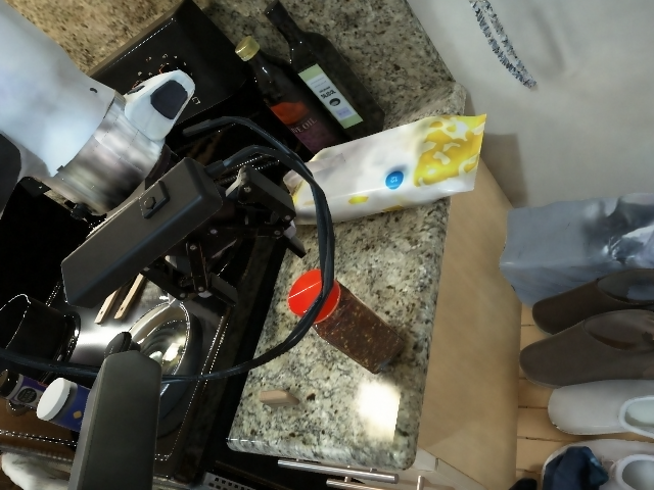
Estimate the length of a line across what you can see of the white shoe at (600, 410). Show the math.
True size ≈ 7.9 cm
Opposite edges: (600, 381), (600, 433)
Apparent size = 433 - 381 = 52 px
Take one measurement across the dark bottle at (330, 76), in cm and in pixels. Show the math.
True size ≈ 7.6 cm
Opposite edges: (310, 93), (347, 64)
Apparent size = √((347 - 310)² + (93 - 64)²) = 47 px
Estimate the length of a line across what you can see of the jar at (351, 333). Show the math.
True size ≈ 5.8 cm
Opposite edges: (338, 349), (371, 309)
Apparent size = √((371 - 338)² + (349 - 309)²) = 52 px
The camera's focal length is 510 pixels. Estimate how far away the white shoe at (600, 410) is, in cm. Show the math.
Depth = focal length · true size / apparent size = 510 · 7.9 / 52 = 77.5 cm
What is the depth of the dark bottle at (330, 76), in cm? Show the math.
Depth = focal length · true size / apparent size = 510 · 7.6 / 47 = 82.5 cm
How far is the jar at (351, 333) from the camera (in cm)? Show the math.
Depth = focal length · true size / apparent size = 510 · 5.8 / 52 = 56.9 cm
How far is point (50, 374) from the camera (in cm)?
102.2
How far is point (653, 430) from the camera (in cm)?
71.6
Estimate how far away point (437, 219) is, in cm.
70.5
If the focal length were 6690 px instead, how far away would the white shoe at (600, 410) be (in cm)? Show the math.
Depth = focal length · true size / apparent size = 6690 · 7.9 / 52 = 1016.4 cm
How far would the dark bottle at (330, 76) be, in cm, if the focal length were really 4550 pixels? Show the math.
Depth = focal length · true size / apparent size = 4550 · 7.6 / 47 = 735.7 cm
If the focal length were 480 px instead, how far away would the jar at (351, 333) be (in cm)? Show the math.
Depth = focal length · true size / apparent size = 480 · 5.8 / 52 = 53.5 cm
